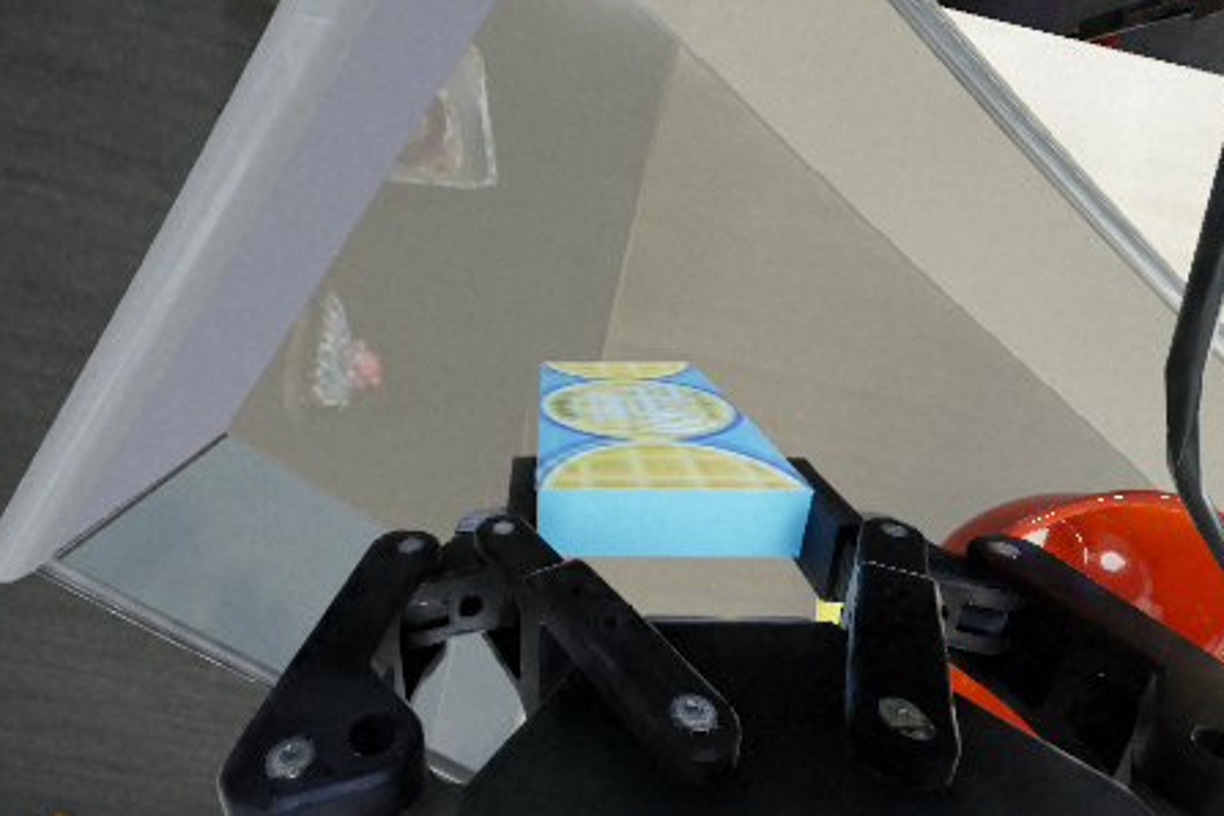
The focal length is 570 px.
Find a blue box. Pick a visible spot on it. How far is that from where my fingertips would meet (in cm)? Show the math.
Where the fingertips would meet: at (653, 478), depth ≈ 17.0 cm
Blue box: at (603, 488), depth ≈ 13.9 cm
Forward = object depth - fingertip depth = 13.9 - 17.0 = -3.1 cm
Right of the fingertips ≈ -1.8 cm
Down from the fingertips ≈ 0.0 cm
Total distance = sqrt(forward^2 + right^2 + down^2) = sqrt((-3.1)^2 + (-1.8)^2 + 0.0^2) = 3.6 cm
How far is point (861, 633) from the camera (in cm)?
8.3
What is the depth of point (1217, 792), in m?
0.068
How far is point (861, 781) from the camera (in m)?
0.068
